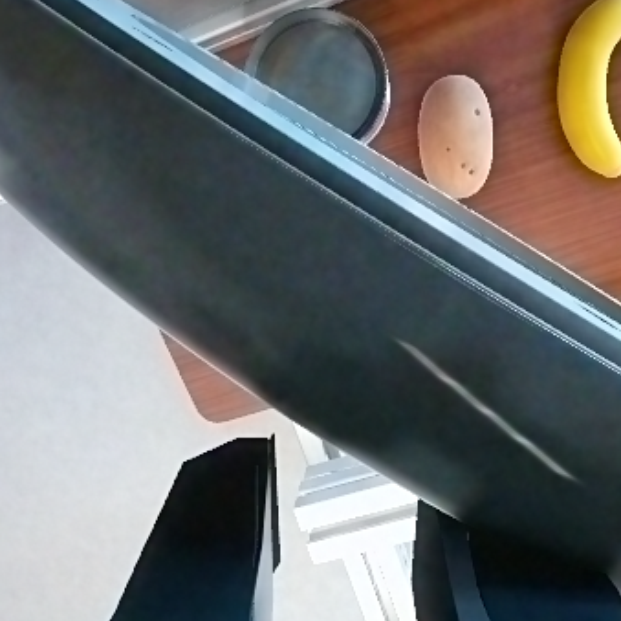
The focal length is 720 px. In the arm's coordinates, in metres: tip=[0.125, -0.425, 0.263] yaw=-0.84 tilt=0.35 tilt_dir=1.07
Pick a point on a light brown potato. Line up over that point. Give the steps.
Light brown potato: at (446, 154)
Where the gripper would land: (377, 238)
Error right in the image ≈ 0.032 m
Error up in the image ≈ 0.046 m
Image right, in the arm's axes = (cos(yaw), sin(yaw)) = (cos(-0.84), sin(-0.84)) = (0.667, -0.745)
Image up, in the arm's axes = (-sin(yaw), cos(yaw)) = (0.745, 0.667)
Move = error right × image right + error up × image up = 0.032 × (0.667, -0.745) + 0.046 × (0.745, 0.667) = (0.056, 0.007) m
New position = tip + move = (0.125, -0.425) + (0.056, 0.007) = (0.181, -0.418) m
Distance to move = √(0.056² + 0.007²) = 0.056 m
Lined up already (within 0.02 m)? 0.056 ≥ 0.02, so no
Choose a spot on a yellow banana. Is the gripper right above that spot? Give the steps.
Yellow banana: at (588, 112)
Where the gripper would land: (377, 238)
Error right in the image ≈ 0.101 m
Error up in the image ≈ 0.066 m
Image right, in the arm's axes = (cos(yaw), sin(yaw)) = (cos(-0.84), sin(-0.84)) = (0.667, -0.745)
Image up, in the arm's axes = (-sin(yaw), cos(yaw)) = (0.745, 0.667)
Move = error right × image right + error up × image up = 0.101 × (0.667, -0.745) + 0.066 × (0.745, 0.667) = (0.117, -0.031) m
New position = tip + move = (0.125, -0.425) + (0.117, -0.031) = (0.242, -0.456) m
Distance to move = √(0.117² + (-0.031)²) = 0.121 m
Lined up (within 0.02 m)? 0.121 ≥ 0.02, so no
